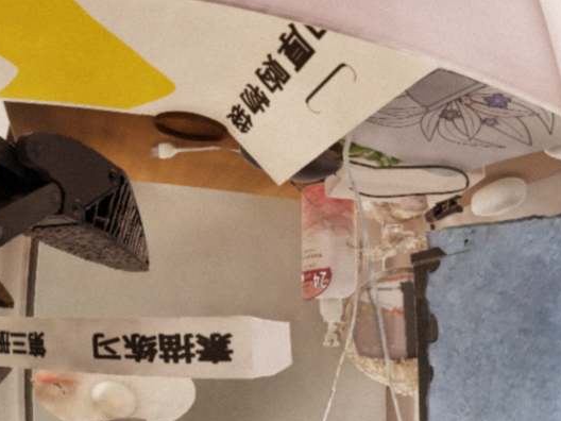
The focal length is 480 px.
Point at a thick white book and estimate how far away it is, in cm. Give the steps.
Pixel: (130, 352)
Edge pixels: (136, 317), (136, 376)
Apparent size = 376 - 317 = 59 px
True size ≈ 2.2 cm
Distance = focal length * true size / apparent size = 480 * 2.2 / 59 = 17.9 cm
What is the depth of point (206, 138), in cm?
41.2
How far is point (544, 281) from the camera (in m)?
0.359
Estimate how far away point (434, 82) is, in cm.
26.8
